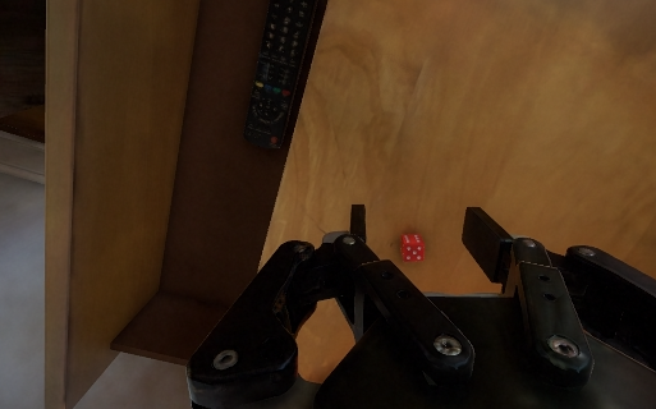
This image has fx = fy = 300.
between the spot at <239, 143> and the black tv remote seen at <279, 42> which is further from camera
Answer:
The spot at <239, 143>.
Tell me the depth offset from the spot at <436, 252> to the spot at <132, 138>.
Answer:
Roughly 11 centimetres.
Where along the depth axis is the spot at <307, 127>, counting from the camera?
Answer:
Roughly 19 centimetres.
Which has the larger depth value, the spot at <58, 92> or the spot at <168, 13>?
Answer:
The spot at <168, 13>.
From the camera's point of view, is the spot at <333, 111> more than 24 centimetres away? Yes or no?
Answer:
No.
